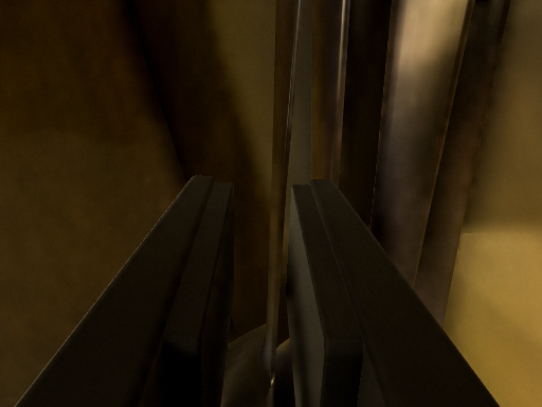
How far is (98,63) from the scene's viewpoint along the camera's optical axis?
0.398 feet

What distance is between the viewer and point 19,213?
4.09 inches

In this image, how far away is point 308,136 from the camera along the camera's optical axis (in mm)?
100

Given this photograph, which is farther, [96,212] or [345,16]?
[96,212]

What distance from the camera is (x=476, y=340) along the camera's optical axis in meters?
0.09

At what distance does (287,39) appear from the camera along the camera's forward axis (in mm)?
63

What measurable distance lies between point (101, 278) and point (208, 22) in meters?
0.08

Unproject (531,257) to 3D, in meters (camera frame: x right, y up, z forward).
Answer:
(0.048, -0.010, 0.076)

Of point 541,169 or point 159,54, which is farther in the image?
point 159,54

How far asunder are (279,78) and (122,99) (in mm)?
75

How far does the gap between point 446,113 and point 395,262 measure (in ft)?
0.10

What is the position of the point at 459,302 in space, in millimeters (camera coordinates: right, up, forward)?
(40, -21, 88)

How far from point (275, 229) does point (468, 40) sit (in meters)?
0.05

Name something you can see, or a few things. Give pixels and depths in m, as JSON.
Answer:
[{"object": "metal utensil", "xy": [246, 377], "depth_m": 0.093}]

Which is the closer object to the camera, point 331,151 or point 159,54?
point 331,151

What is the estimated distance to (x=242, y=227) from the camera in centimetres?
12.8

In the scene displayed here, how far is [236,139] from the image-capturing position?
0.12 metres

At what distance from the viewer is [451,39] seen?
0.06 m
